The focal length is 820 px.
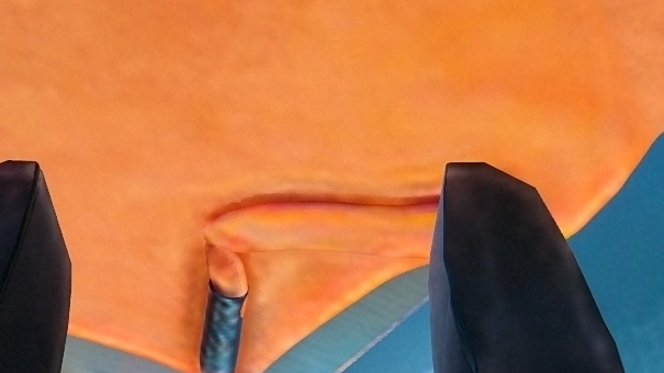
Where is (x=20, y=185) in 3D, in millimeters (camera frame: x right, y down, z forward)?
(-41, 0, 108)

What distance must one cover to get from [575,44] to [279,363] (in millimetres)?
167

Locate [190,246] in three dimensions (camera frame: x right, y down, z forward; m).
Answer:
(-0.044, 0.019, 0.256)

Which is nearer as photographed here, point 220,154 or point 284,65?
point 284,65

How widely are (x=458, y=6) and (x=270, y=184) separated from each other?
0.252ft

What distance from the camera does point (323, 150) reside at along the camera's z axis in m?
0.225

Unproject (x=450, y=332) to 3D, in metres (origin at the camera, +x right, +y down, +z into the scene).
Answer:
(0.014, 0.017, 0.095)

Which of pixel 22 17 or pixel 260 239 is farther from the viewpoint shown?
pixel 260 239

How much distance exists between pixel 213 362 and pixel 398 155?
0.352 feet

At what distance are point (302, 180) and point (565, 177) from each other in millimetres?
72

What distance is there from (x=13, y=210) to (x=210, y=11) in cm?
10.3

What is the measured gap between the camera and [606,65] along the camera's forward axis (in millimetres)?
200

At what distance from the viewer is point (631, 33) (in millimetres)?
194

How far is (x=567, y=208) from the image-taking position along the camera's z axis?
0.222m

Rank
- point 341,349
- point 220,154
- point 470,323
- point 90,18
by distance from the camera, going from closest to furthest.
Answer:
point 470,323, point 90,18, point 220,154, point 341,349

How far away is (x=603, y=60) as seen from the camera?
0.199 m

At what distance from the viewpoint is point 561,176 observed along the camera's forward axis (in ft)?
0.708

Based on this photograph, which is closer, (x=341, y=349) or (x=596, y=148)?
(x=596, y=148)

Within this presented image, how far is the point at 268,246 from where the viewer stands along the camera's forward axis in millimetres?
239

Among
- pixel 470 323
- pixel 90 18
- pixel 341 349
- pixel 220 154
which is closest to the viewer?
pixel 470 323

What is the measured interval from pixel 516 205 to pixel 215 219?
0.486 feet

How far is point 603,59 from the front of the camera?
199mm

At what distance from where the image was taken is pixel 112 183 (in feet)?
0.782
